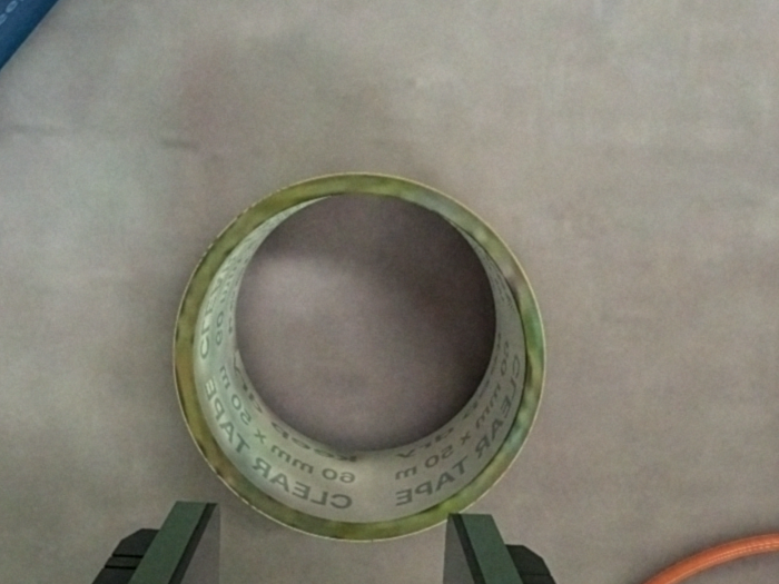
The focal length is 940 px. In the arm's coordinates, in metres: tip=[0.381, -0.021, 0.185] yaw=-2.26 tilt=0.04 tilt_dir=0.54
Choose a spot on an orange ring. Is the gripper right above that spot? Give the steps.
Orange ring: at (741, 546)
Spot straight below the gripper: (356, 400)
Offset right in the picture ≈ 0.114 m
Offset up in the picture ≈ -0.036 m
Picture right, in the arm's axes = (cos(yaw), sin(yaw)) = (cos(-2.26), sin(-2.26)) = (-0.636, -0.772)
Picture up, in the arm's axes = (-sin(yaw), cos(yaw)) = (0.772, -0.636)
Move = offset right * picture right + offset up * picture up = 0.114 * (-0.636, -0.772) + (-0.036) * (0.772, -0.636) = (-0.100, -0.065) m
Goal = tip + move = (0.381, -0.021) + (-0.100, -0.065) = (0.281, -0.086) m
Distance to move = sqrt((-0.100)^2 + (-0.065)^2) = 0.119 m
Lined up (within 0.02 m)? 0.119 >= 0.02, so no
